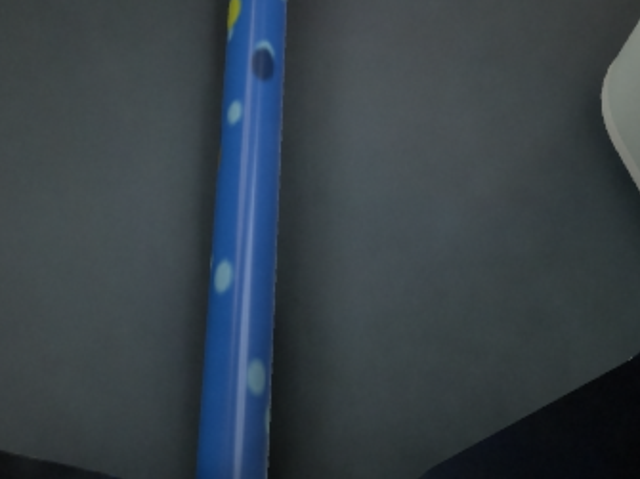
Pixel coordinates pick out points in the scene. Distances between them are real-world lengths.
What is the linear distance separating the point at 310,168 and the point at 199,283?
0.068ft

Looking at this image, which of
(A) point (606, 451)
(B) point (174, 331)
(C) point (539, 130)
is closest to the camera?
(A) point (606, 451)

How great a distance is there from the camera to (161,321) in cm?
11.2

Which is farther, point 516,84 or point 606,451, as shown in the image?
point 516,84

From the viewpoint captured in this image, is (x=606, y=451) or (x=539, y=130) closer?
(x=606, y=451)

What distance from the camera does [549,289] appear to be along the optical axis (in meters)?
0.124

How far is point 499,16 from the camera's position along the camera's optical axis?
0.462 feet

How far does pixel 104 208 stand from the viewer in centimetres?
11.5

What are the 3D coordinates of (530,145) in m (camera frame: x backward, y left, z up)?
(-0.133, -0.028, 0.012)

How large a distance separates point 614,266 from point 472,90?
0.097 feet

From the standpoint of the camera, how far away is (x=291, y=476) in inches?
4.25

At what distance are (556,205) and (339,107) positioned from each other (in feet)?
0.101

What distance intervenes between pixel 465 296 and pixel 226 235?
3.2 centimetres

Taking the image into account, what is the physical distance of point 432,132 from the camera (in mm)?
130

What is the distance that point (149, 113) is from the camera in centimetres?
12.2

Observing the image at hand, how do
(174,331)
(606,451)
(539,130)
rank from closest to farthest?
(606,451)
(174,331)
(539,130)

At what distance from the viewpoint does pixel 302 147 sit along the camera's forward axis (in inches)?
4.91

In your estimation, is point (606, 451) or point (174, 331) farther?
point (174, 331)

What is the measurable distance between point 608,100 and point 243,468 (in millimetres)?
69

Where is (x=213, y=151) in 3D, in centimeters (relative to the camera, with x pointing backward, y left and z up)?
(-12.2, 1.3, 1.1)

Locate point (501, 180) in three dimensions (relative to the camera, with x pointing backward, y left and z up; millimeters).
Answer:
(-129, -23, 8)

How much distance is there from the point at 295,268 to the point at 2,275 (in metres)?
0.032

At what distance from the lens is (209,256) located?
11.6 cm
